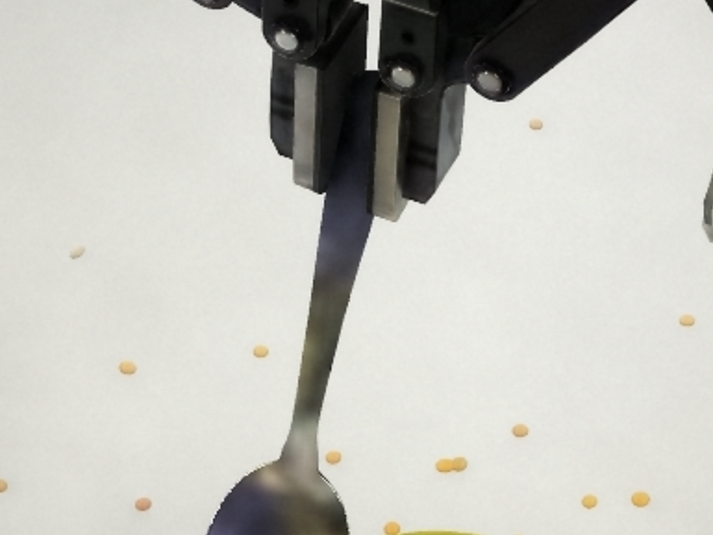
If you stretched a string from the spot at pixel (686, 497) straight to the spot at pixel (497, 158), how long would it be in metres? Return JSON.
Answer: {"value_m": 0.136}
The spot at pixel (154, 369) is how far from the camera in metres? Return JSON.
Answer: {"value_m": 1.070}
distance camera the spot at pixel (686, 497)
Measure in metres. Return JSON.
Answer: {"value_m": 1.033}
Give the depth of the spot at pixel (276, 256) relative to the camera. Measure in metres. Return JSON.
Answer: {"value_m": 1.096}
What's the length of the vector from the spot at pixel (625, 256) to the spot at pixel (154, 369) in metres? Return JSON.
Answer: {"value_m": 0.138}
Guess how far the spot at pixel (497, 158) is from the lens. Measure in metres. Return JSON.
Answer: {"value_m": 1.118}
